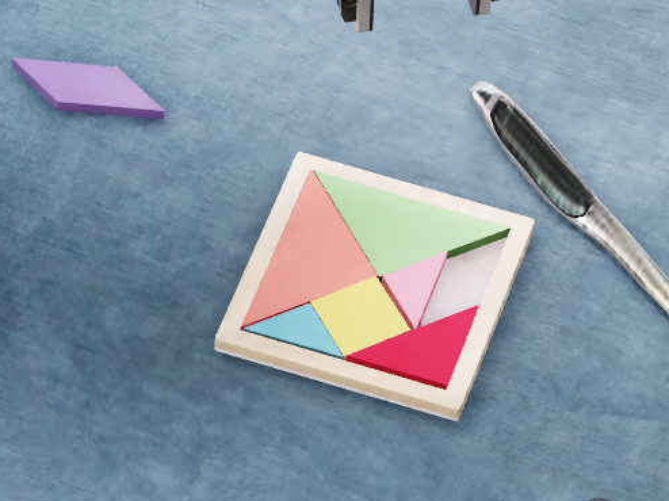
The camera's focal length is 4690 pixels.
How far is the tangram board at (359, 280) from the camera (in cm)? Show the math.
True span ≈ 11.6 cm
Edges: (254, 249), (498, 321)
Apparent span = √((498 − 254)² + (321 − 249)²) = 254 px
Depth = focal length × true span ÷ apparent span = 4690 × 11.6 ÷ 254 = 214.2 cm
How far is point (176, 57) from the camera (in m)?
2.213
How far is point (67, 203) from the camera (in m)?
2.155
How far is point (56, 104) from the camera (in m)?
2.187
